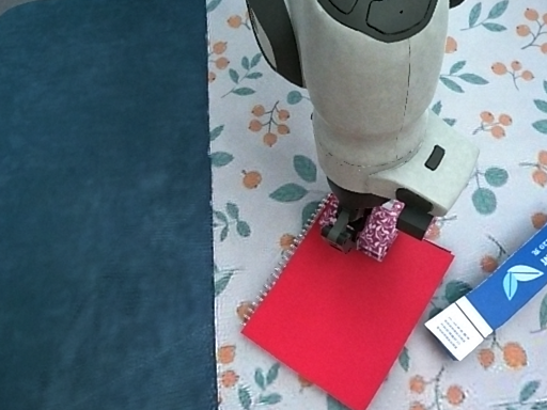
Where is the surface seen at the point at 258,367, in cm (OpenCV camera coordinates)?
(-1.8, 18.8, 52.2)

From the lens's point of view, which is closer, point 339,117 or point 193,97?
point 339,117

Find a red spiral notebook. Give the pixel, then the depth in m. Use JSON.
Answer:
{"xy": [364, 322], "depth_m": 0.511}

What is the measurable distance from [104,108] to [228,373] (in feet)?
1.351

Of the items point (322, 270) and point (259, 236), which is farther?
point (259, 236)

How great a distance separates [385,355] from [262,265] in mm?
182

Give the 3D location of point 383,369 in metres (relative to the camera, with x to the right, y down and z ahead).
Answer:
(0.120, 0.181, 0.488)

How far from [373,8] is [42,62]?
63.7cm

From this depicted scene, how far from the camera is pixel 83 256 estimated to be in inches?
23.60

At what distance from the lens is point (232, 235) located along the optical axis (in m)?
0.588

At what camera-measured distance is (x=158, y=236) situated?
60.0 cm

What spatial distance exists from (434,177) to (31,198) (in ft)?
1.744

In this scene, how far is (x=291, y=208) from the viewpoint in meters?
0.595

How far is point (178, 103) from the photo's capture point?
2.218 feet

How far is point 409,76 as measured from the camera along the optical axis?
256 mm

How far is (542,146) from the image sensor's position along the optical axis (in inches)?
23.45

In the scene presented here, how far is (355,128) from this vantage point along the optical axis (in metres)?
0.297
